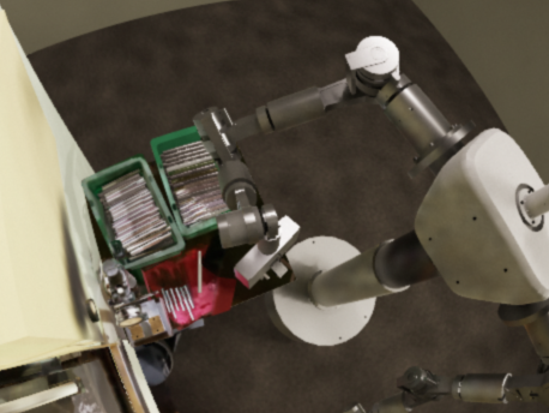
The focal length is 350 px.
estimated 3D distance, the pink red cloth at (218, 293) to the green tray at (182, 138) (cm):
47.4
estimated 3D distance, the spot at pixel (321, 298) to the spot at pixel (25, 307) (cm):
128.8
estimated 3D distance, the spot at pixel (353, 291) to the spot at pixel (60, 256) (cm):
93.5
